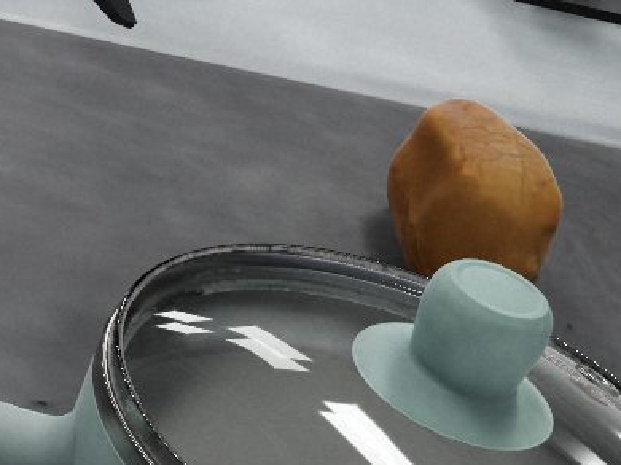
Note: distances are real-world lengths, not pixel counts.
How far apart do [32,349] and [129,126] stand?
0.174 m

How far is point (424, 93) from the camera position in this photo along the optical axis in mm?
1067

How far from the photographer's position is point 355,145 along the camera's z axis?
0.996 m

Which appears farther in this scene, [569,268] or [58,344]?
[569,268]

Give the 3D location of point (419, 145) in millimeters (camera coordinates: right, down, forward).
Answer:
(38, -30, 922)

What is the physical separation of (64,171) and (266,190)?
0.266 ft

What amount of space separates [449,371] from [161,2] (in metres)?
0.469

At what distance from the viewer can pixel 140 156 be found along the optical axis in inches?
36.14

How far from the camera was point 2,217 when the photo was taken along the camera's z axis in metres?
0.842

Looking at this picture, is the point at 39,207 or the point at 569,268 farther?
the point at 569,268

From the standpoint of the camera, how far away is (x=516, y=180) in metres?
0.891

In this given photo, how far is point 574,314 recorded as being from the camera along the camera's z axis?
37.00 inches

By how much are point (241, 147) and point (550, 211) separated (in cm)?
12.2

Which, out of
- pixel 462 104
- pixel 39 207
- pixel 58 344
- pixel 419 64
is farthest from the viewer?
pixel 419 64

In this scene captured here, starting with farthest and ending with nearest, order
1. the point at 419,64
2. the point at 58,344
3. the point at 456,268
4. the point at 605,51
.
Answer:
the point at 605,51 > the point at 419,64 > the point at 58,344 > the point at 456,268

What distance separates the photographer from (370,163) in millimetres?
987

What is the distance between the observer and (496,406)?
1.972 ft

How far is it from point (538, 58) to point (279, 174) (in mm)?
229

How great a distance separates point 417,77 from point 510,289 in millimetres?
479

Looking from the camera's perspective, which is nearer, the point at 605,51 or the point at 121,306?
the point at 121,306

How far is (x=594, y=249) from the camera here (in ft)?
3.270

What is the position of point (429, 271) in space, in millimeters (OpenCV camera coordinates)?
(39, 13, 891)

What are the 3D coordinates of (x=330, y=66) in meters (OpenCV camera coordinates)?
(0.008, -0.065, 1.053)
